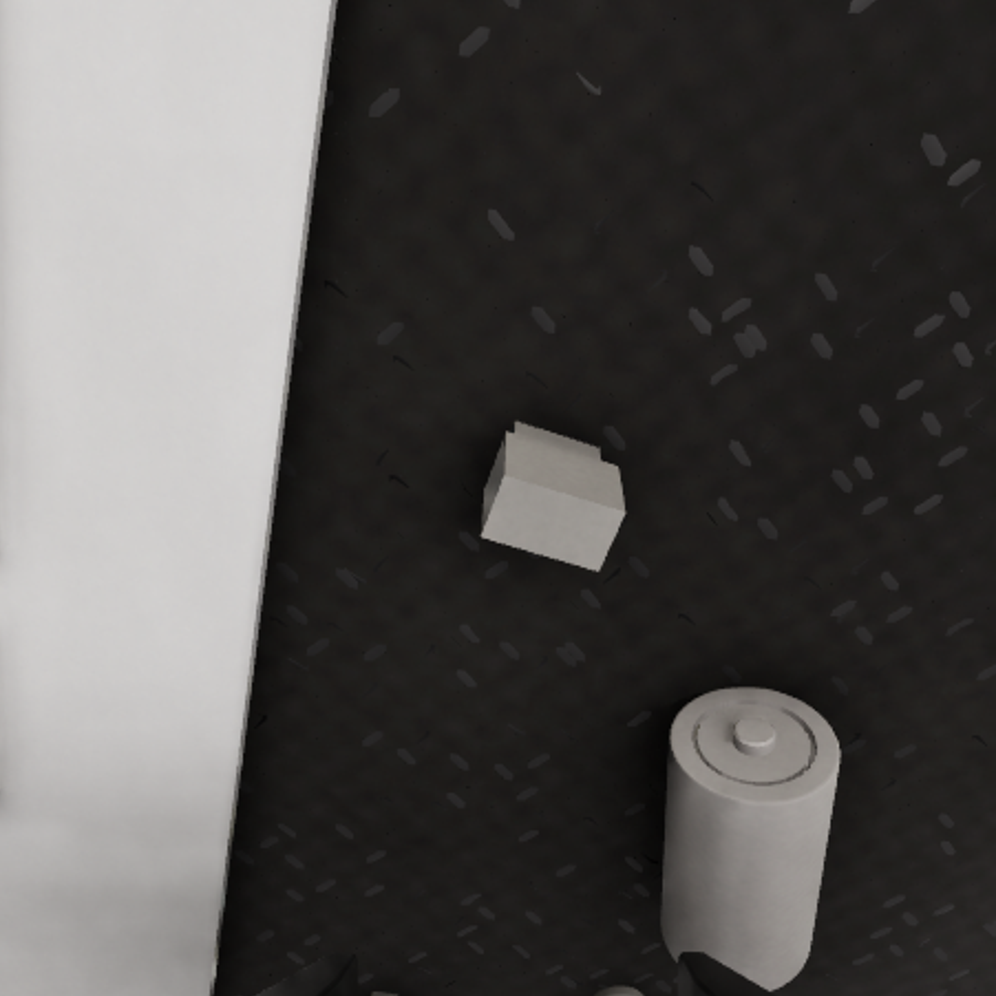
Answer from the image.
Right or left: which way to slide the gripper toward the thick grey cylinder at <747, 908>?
right
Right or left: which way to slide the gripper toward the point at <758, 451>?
right
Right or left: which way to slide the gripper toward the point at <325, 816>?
left
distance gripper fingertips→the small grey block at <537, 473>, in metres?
0.081 m
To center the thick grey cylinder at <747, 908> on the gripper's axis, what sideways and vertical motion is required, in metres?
right by 0.045 m, down by 0.011 m
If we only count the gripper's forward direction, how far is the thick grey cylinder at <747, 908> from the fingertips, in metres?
0.037 m
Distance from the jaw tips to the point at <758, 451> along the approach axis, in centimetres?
3.8 cm
